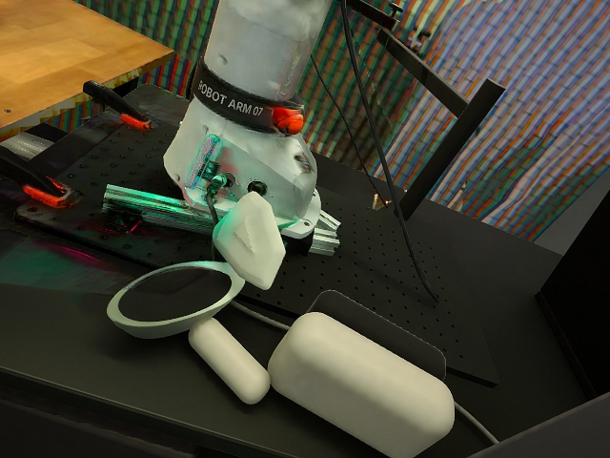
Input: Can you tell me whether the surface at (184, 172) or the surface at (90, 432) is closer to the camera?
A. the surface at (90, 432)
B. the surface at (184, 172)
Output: A
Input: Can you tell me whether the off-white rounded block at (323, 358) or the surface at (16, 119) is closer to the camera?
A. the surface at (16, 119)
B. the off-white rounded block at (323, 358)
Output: B
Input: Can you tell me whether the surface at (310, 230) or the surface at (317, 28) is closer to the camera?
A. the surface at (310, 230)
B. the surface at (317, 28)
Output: B
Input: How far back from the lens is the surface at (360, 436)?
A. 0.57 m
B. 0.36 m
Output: B
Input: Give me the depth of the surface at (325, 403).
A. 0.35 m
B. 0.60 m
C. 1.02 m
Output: A
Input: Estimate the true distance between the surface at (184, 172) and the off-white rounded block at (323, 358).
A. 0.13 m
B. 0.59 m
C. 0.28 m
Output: C
